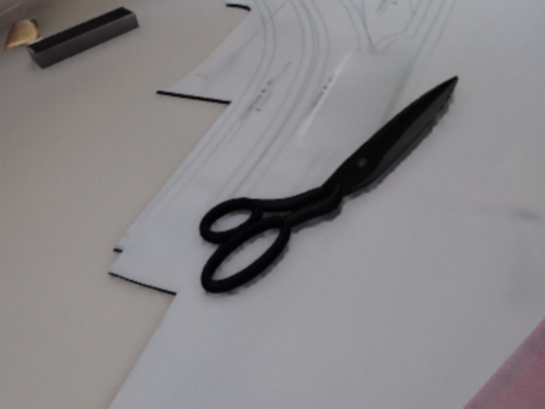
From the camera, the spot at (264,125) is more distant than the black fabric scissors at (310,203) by 97 millimeters.
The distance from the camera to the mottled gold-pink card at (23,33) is 673 millimeters.
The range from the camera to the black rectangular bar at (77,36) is 595 millimeters.
